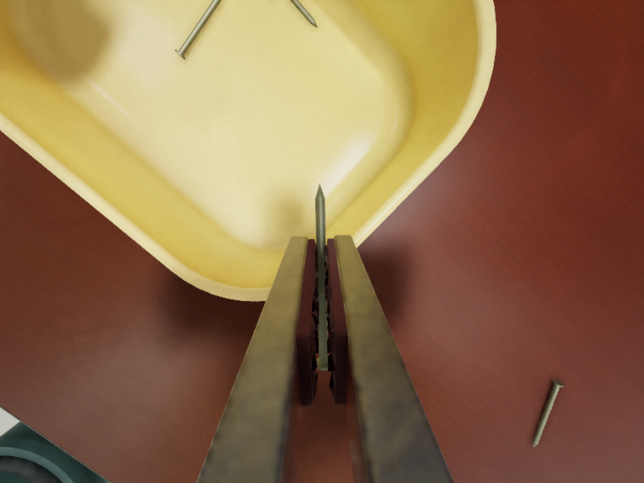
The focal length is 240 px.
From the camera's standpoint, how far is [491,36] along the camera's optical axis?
8.5 cm

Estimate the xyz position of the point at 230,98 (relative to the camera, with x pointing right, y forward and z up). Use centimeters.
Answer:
(-5.6, 14.5, 8.7)

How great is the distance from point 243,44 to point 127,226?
0.122 meters

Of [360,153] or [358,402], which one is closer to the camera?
[358,402]

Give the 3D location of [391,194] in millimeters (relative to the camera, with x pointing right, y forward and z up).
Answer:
(29, 99, 20)

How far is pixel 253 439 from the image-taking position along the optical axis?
2.3 cm

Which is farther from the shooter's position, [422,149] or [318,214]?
[422,149]

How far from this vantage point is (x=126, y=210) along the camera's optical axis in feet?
0.338

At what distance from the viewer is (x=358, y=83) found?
0.143 metres

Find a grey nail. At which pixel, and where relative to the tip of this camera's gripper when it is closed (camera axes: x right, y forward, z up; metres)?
(183, 51), offset (-0.080, 0.062, 0.117)

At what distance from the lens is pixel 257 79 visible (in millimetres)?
143

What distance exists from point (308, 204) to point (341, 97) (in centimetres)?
6.7

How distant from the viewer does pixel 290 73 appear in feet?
0.467

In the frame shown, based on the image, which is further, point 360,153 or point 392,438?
point 360,153

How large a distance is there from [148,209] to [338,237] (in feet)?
0.327

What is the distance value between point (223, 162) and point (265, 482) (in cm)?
16.1

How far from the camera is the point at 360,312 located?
4.0 centimetres

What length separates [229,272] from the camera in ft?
0.380
